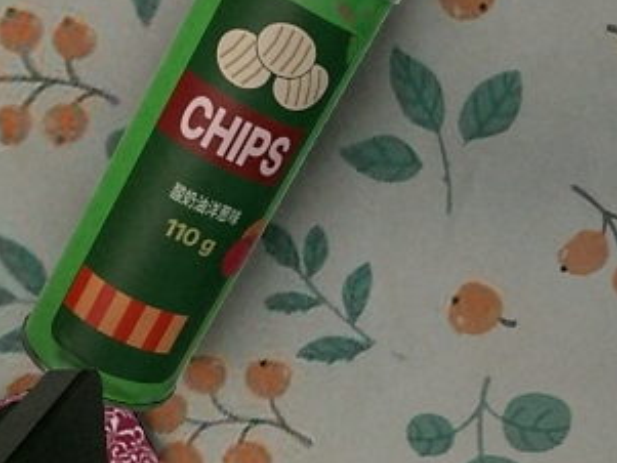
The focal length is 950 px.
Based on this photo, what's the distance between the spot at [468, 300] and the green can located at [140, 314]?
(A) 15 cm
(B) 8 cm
A
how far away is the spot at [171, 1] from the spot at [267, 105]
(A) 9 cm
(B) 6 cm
A
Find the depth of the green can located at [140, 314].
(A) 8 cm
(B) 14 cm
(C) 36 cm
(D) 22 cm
C
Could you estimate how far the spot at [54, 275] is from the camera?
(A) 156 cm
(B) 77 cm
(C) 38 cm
C
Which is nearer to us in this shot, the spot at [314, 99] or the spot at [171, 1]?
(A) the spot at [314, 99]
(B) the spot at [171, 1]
A
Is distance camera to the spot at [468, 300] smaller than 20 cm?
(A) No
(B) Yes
A
